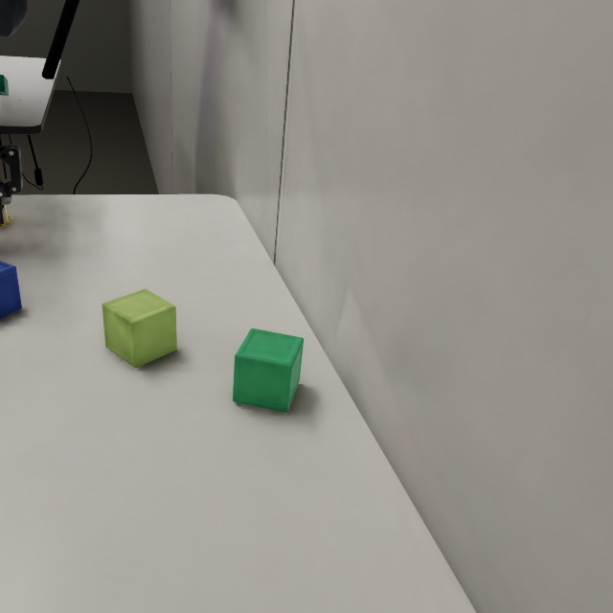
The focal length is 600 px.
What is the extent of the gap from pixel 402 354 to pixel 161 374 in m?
0.25

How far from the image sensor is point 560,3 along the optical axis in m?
0.30

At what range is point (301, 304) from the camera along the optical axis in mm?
759

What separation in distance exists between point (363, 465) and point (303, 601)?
142mm

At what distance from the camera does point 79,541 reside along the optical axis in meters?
0.42

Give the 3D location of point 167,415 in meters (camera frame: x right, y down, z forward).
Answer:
(-0.128, 0.100, 0.552)

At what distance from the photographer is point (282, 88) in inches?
30.91

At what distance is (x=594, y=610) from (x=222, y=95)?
110.0cm

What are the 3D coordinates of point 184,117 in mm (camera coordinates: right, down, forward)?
(-368, -570, 1803)

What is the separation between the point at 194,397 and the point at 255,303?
207mm

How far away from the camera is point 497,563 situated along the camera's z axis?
381mm

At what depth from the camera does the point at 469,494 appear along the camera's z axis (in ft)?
1.34

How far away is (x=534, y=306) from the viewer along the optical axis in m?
0.33

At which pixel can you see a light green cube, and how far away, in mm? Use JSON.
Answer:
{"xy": [129, 338], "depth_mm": 598}

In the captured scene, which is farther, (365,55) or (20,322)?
(20,322)

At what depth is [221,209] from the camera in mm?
1055

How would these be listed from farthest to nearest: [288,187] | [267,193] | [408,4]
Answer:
1. [267,193]
2. [288,187]
3. [408,4]

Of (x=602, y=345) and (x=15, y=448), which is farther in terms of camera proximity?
(x=15, y=448)
